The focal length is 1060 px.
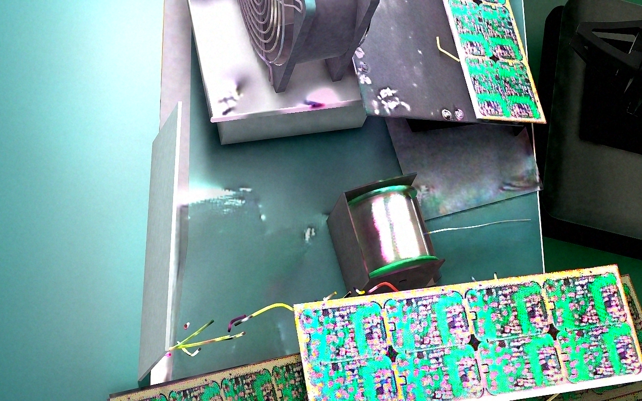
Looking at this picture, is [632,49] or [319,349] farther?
[632,49]

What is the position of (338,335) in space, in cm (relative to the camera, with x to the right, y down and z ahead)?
(1.4, 11.0, 85.8)

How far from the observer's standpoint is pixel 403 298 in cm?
87.9

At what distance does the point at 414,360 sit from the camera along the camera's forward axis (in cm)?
86.2

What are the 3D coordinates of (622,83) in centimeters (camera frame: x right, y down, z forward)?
(32.3, -12.5, 113.4)

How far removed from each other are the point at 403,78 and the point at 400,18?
0.07 meters

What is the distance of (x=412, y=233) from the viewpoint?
1043 mm

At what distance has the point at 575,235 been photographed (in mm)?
1948

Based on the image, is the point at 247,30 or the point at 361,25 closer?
the point at 361,25

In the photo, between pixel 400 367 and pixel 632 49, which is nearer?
pixel 400 367

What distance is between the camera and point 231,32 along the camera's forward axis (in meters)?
1.08

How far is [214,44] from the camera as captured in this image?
3.508ft

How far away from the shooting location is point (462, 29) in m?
1.13

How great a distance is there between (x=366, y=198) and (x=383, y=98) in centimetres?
10.3

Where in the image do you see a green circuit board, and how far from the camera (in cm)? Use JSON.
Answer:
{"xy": [482, 67], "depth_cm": 112.4}

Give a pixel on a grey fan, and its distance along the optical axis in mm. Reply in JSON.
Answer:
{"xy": [321, 26], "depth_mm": 966}

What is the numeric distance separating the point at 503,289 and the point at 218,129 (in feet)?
1.26

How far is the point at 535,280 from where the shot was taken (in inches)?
35.70

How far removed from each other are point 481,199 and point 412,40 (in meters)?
0.19
